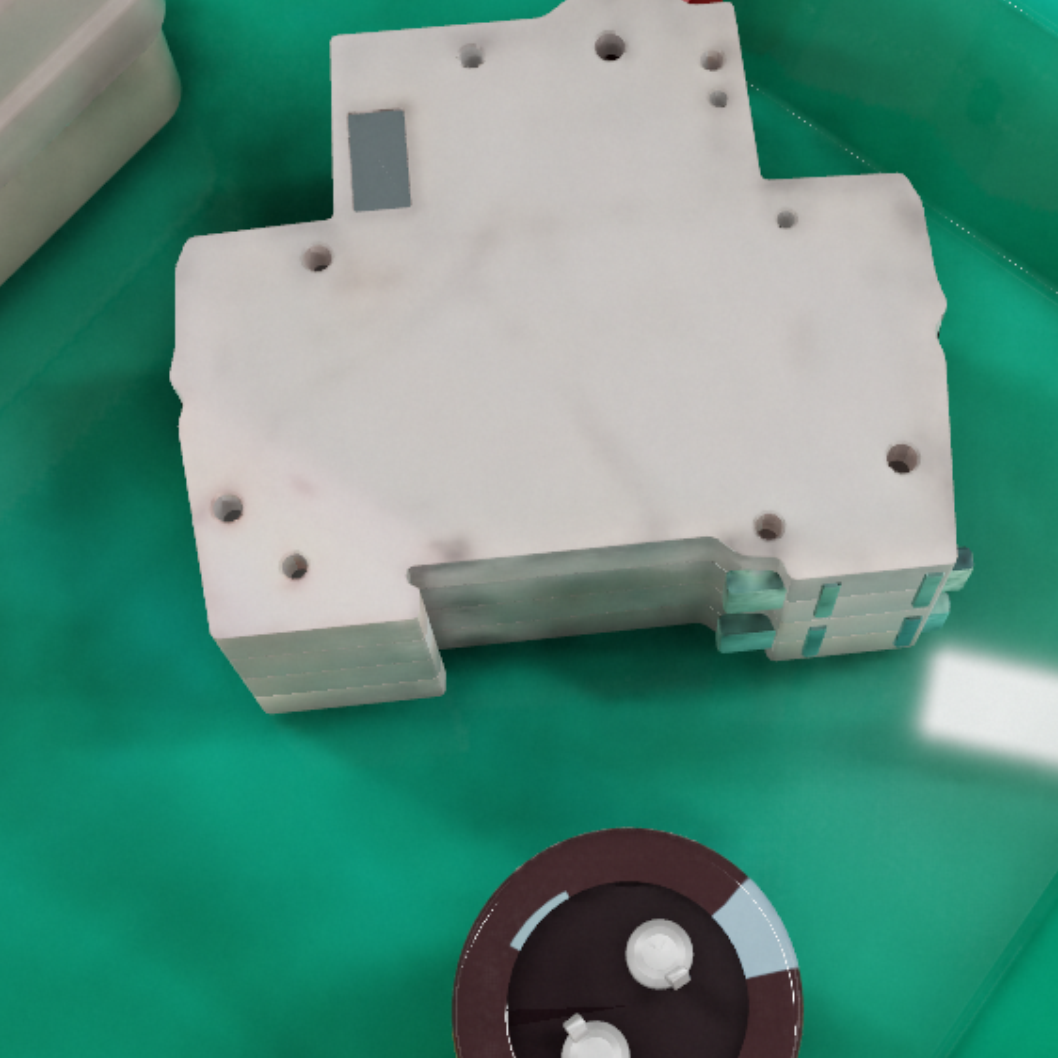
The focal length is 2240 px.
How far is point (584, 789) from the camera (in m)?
0.247
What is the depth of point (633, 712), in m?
0.250
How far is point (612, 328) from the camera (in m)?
0.230
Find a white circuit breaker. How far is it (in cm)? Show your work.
Location: (676, 416)
Edge pixels: (171, 361), (937, 281)
Span in the image = sqrt((937 - 171)**2 + (361 - 281)**2) = 770 px
Actual span ~ 7.9 cm
Depth = focal length * actual span / span in the image = 2240 * 7.9 / 770 = 23.0 cm
